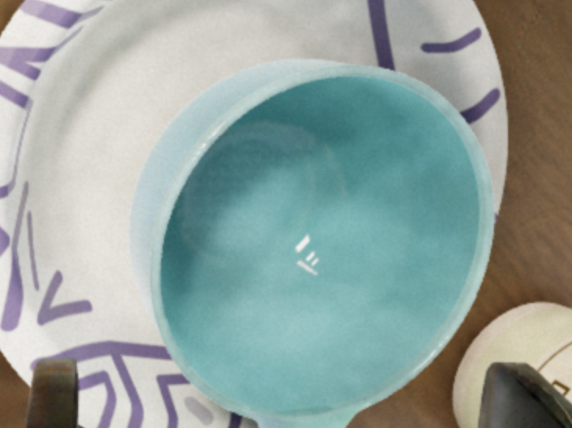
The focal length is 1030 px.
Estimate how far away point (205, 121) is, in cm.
23.5
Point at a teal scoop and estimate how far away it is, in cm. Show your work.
Pixel: (330, 258)
Endpoints: (128, 228), (402, 387)
Size in pixels = sqrt((402 - 128)**2 + (387 - 228)**2) = 317 px
Actual size ~ 8.4 cm
Distance from the camera = focal length * actual size / size in pixels = 1030 * 8.4 / 317 = 27.3 cm
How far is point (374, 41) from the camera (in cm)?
27.9
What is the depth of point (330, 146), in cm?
29.4
